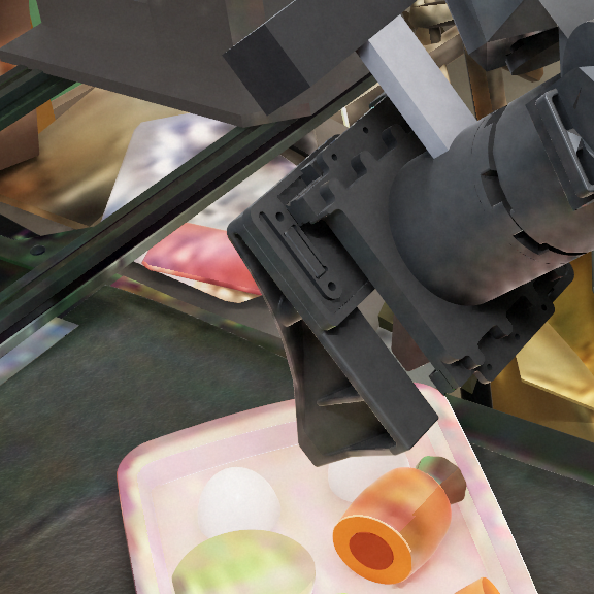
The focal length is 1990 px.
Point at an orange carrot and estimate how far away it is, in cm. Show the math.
Position in the image: (403, 509)
Endpoints: (356, 573), (447, 459)
Apparent span = √((447 − 356)² + (573 − 459)²) = 146 px
Real span ≈ 6.0 cm
Distance from the camera = focal length × real span ÷ apparent span = 1990 × 6.0 ÷ 146 = 81.8 cm
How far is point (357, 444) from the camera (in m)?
0.735
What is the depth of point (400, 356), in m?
0.805
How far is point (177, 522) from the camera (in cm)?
85.4
